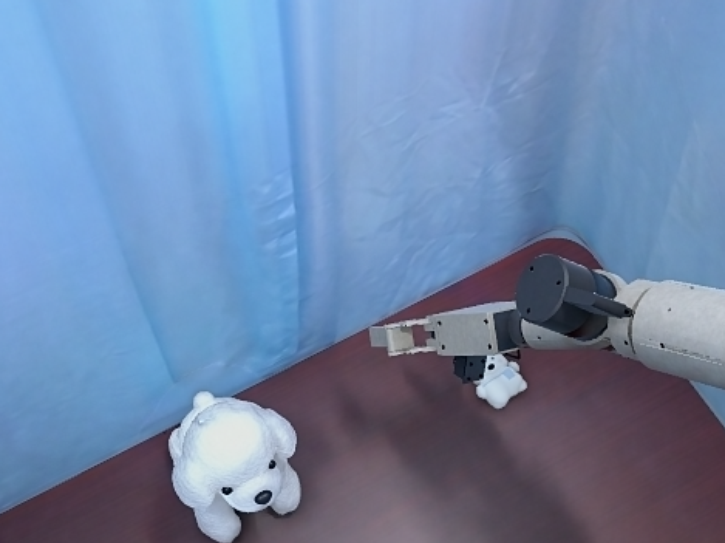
Given the white plush dog seen at [248, 443] and the surface at [629, 373], return the one farther from the camera. Answer in JSON. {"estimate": "surface at [629, 373]"}
the depth at the surface at [415, 495]? Give it in m. Answer in JSON. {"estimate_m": 1.25}
Which is further off, the surface at [504, 421] or the surface at [207, 437]? Answer in JSON. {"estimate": "surface at [504, 421]"}
How far is the surface at [676, 395] from me, looking through this camera? Give it in m. Answer in JSON. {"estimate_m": 1.32}
Depth to the surface at [121, 540], please. Give it in m. Answer in JSON. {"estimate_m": 1.22}
What's the distance to the surface at [701, 515] from the camera position? Give it in m. Answer in JSON. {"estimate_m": 1.24}
